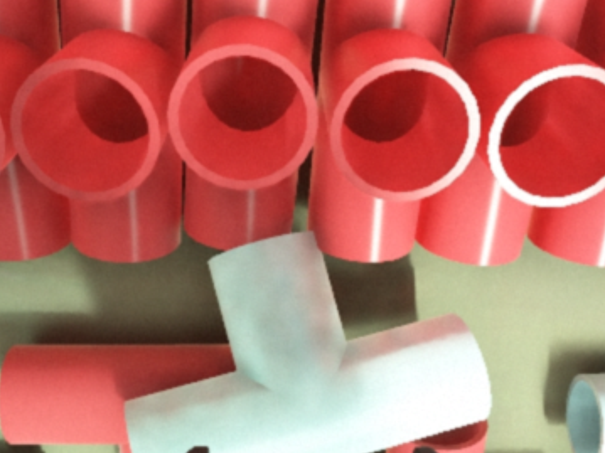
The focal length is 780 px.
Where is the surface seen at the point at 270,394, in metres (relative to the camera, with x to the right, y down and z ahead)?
(-0.006, 0.033, 0.152)

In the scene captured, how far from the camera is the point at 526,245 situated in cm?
18.6

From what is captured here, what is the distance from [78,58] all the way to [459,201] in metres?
0.078

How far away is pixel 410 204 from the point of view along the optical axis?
159mm

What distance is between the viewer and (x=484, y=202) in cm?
15.5

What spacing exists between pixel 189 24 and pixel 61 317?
0.078 m

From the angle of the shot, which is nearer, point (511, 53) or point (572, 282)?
point (511, 53)

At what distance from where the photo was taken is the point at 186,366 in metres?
0.177

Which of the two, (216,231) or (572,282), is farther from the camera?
(572,282)

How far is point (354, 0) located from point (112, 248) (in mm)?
66

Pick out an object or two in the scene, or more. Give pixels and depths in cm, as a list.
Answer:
- red tee (243, 196): 15.3 cm
- white tee (361, 384): 15.4 cm

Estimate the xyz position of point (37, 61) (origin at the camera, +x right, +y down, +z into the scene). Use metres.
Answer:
(-0.048, -0.030, 0.144)

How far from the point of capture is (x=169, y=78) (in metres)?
0.139

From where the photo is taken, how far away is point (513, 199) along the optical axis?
0.156m

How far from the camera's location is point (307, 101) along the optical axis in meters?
0.121

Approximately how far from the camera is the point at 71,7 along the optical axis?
141 millimetres

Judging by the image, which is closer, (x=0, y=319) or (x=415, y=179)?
(x=415, y=179)

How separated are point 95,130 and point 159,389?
5.9 cm
